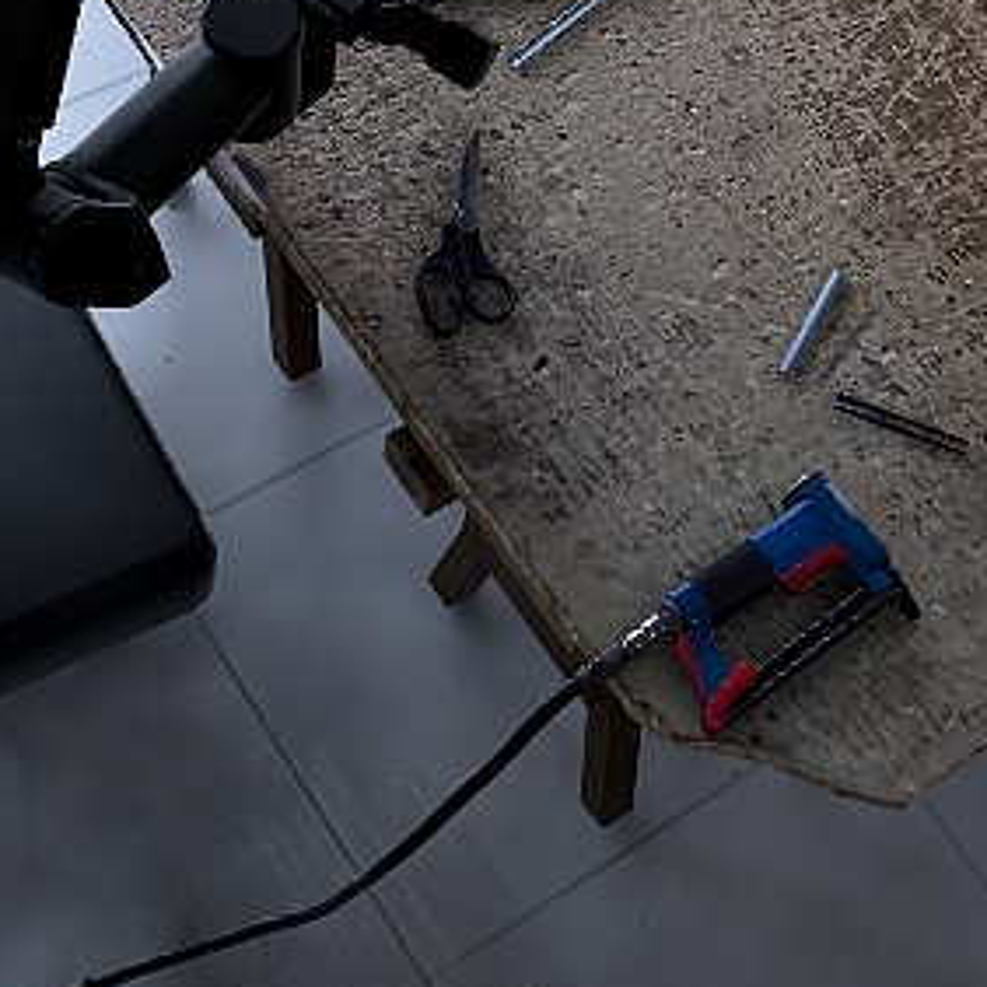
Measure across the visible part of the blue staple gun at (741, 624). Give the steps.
Physical size ~ 11.4 cm
Edges: (696, 572), (791, 682)
Size in pixels = sqrt((791 - 696)**2 + (682 - 572)**2) = 145 px
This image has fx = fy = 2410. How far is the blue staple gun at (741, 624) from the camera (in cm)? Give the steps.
Distance from the camera = focal length * physical size / size in pixels = 2410 * 11.4 / 145 = 189.5 cm
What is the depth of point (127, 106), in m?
1.79
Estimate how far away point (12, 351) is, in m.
2.62
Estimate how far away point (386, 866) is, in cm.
195.0
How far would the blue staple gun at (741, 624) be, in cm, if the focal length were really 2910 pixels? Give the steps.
Distance from the camera = focal length * physical size / size in pixels = 2910 * 11.4 / 145 = 228.8 cm
